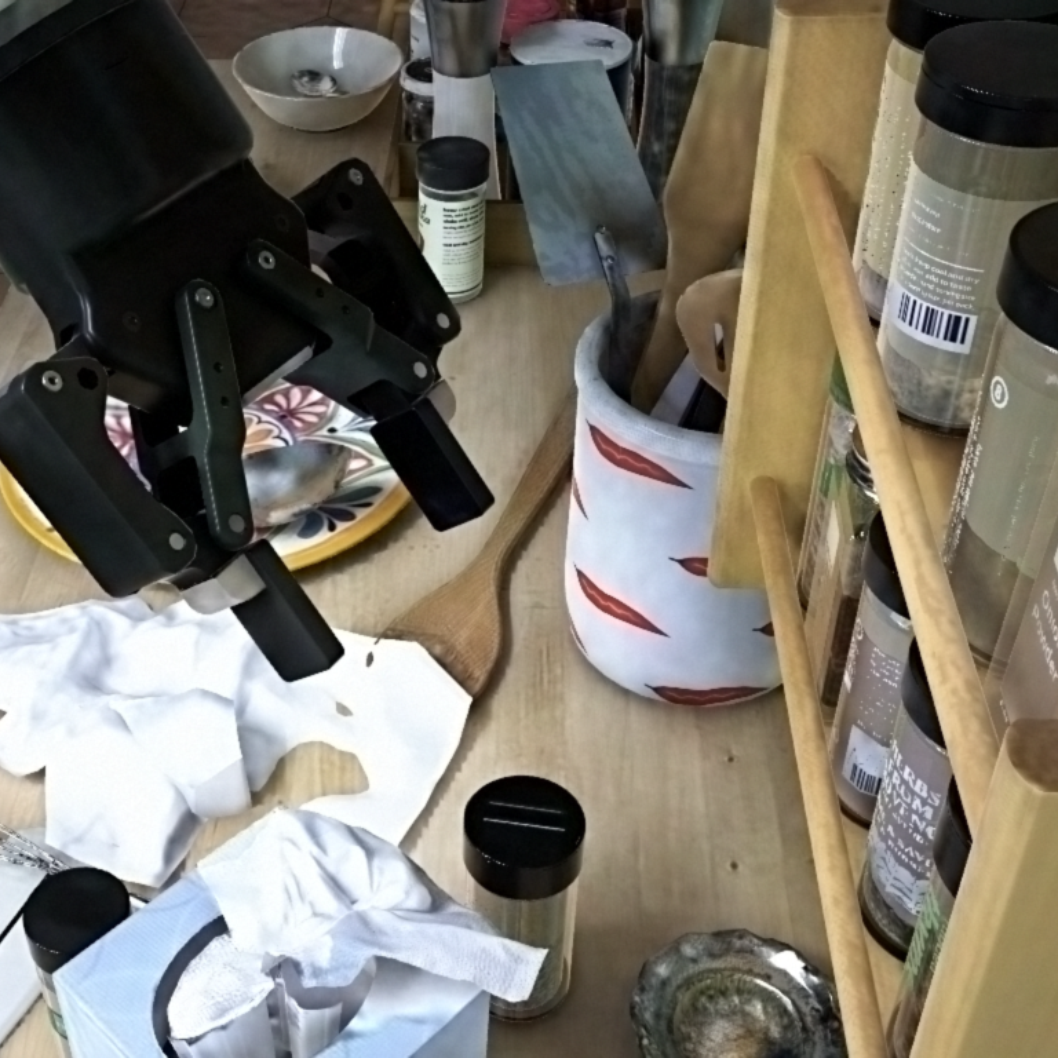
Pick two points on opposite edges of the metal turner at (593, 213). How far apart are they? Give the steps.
Physical size ≈ 15.4 cm
Edges: (555, 62), (629, 356)
Size in pixels = √((629 − 555)² + (356 − 62)²) = 303 px
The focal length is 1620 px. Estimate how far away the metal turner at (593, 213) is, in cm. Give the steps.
Depth = focal length × physical size / size in pixels = 1620 × 15.4 / 303 = 82.3 cm
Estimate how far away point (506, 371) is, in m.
1.088
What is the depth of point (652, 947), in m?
0.732
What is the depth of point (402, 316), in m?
0.480
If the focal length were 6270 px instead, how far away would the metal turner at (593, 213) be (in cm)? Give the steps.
Depth = focal length × physical size / size in pixels = 6270 × 15.4 / 303 = 318.7 cm
